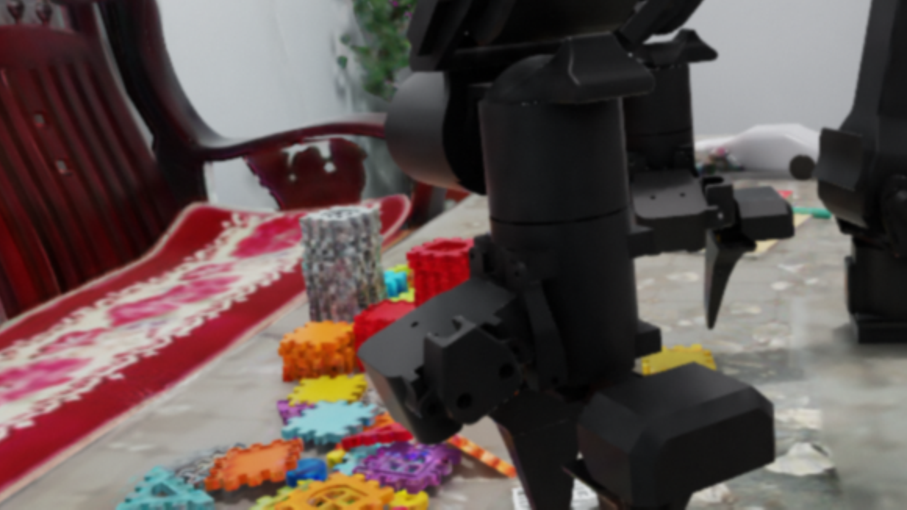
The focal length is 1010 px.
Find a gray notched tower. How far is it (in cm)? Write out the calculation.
Position in the image: (351, 216)
Endpoints: (298, 220), (379, 214)
Size in pixels = √((379 − 298)² + (220 − 214)²) = 81 px
Physical size ≈ 6.8 cm
Distance = focal length × physical size / size in pixels = 1010 × 6.8 / 81 = 84.8 cm
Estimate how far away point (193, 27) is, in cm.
232.7
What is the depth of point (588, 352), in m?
0.39
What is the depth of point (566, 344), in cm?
38.5
